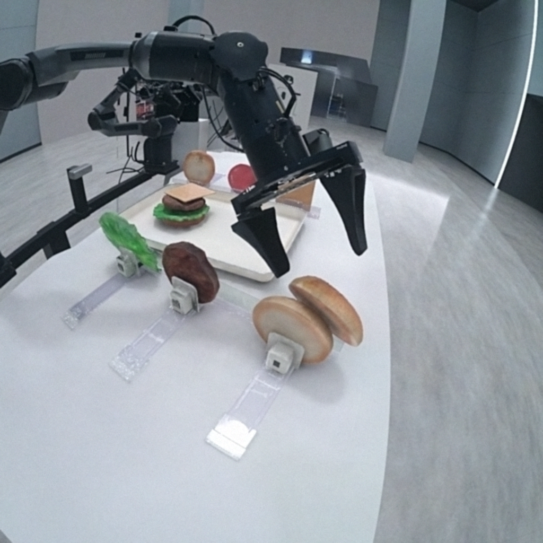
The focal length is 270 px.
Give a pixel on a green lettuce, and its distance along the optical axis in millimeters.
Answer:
[121,229], 336 millimeters

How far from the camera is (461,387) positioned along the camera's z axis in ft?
3.492

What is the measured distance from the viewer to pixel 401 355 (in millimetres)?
1225

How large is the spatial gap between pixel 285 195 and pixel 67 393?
57.1 cm

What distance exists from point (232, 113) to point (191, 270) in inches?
7.33

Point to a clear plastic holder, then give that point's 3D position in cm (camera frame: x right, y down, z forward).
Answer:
(261, 399), at (-1.0, 13.5, 26.1)

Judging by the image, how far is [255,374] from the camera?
0.290 metres

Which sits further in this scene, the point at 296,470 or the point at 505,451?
the point at 505,451

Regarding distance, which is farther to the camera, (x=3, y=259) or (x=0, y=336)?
(x=3, y=259)

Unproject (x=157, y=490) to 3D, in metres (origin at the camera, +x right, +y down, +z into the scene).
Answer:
(-0.104, 0.199, 0.172)

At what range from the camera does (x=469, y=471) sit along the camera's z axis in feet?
2.326

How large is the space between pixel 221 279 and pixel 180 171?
43.57 inches

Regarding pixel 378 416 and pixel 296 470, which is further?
pixel 378 416

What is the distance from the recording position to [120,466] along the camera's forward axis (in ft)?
0.593

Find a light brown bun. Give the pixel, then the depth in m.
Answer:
[295,321], 0.253 m

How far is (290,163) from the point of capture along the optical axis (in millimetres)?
215

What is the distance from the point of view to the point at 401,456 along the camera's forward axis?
2.659ft

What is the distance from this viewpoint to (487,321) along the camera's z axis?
1471mm

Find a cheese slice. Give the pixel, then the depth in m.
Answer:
[191, 189], 0.543 m

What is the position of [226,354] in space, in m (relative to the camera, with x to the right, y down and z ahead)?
(-0.054, 0.099, 0.306)

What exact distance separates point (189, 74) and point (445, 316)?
5.973ft
